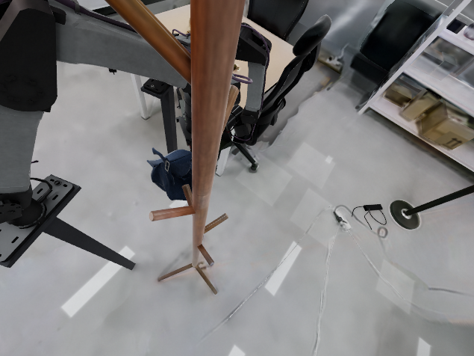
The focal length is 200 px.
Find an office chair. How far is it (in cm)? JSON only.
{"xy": [306, 48], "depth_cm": 93.6}
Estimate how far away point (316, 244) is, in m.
1.652
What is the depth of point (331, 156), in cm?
218.0
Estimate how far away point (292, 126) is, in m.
2.275
